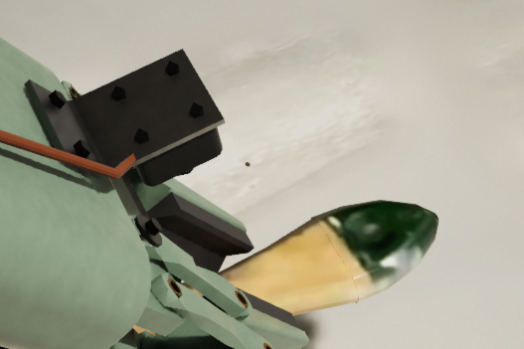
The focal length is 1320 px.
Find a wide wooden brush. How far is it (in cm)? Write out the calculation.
Position in the image: (306, 268)
Edges: (314, 215), (352, 302)
Apparent size = sqrt((352 - 314)^2 + (302 - 215)^2) = 95 px
True size ≈ 3.5 cm
Distance = focal length * true size / apparent size = 1320 * 3.5 / 95 = 48.6 cm
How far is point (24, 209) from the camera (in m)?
0.297
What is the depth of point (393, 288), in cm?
60.8
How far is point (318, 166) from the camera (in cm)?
66.5
